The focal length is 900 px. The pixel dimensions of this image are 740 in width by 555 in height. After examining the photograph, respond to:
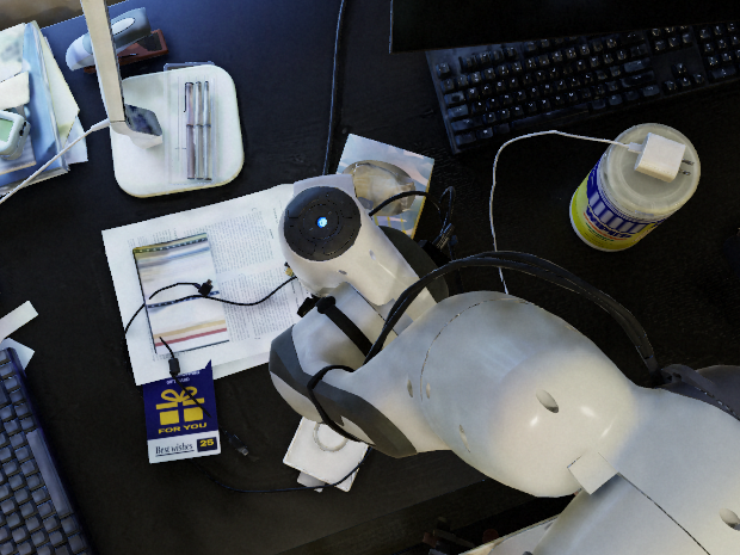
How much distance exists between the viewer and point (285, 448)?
1.166 m

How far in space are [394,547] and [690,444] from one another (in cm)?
145.3

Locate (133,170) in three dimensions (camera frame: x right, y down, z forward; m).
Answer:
(-0.323, -0.146, 1.227)

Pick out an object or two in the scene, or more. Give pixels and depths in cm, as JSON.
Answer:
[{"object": "paper slip", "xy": [17, 316], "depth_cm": 120.0}, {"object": "white power adapter", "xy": [655, 160], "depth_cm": 97.8}, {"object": "white cord", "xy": [98, 127], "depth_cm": 115.7}, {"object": "desk lamp", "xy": [140, 122], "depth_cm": 118.2}]

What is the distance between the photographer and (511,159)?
1230 mm

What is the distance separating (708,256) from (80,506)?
887 millimetres

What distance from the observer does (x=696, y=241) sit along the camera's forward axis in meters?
1.205

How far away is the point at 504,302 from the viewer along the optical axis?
572 millimetres

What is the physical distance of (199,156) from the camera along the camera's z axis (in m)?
1.211

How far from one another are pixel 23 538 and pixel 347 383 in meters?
0.648

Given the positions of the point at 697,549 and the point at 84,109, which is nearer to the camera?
the point at 697,549

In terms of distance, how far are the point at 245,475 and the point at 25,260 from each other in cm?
41.6

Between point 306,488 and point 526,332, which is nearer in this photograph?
point 526,332

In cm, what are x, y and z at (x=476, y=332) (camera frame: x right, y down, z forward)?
(6.4, 3.3, 54.2)

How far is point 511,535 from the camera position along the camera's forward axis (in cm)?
111.8

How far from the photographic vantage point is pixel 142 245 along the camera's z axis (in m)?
1.211

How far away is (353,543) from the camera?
6.048ft
